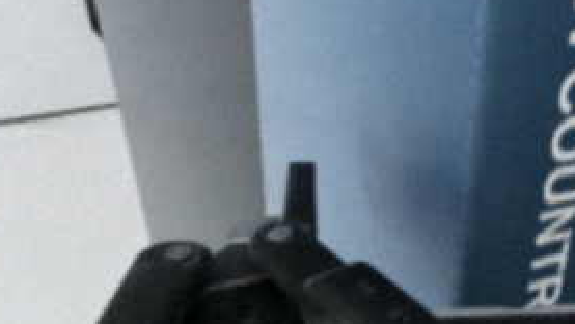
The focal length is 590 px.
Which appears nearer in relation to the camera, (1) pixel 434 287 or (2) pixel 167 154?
(1) pixel 434 287

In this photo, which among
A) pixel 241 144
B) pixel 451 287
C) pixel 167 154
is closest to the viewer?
pixel 451 287

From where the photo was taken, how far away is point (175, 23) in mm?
540

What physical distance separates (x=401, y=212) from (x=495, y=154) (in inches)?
1.61

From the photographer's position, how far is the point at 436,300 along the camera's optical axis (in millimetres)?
131

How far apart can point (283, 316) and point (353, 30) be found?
82mm

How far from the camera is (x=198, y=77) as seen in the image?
0.519 metres

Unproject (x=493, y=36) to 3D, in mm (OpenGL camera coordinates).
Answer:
(36, 22, -100)

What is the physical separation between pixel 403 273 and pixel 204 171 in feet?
1.407

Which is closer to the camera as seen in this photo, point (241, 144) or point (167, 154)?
point (241, 144)

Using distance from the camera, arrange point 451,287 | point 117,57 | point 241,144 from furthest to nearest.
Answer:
point 117,57
point 241,144
point 451,287

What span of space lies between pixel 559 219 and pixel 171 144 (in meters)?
0.555

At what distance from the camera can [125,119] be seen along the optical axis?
80.6 centimetres

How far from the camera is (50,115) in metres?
1.429

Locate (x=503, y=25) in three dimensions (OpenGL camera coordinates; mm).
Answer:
(37, 23, -99)

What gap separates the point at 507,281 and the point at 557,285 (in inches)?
0.55

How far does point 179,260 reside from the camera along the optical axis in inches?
4.35

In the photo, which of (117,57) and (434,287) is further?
(117,57)

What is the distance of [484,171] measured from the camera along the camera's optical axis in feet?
0.359

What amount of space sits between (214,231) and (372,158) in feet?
1.423

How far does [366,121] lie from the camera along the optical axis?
16.1 centimetres

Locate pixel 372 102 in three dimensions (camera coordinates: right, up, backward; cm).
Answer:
(2.3, 1.6, -15.5)

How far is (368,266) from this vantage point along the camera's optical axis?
98 mm
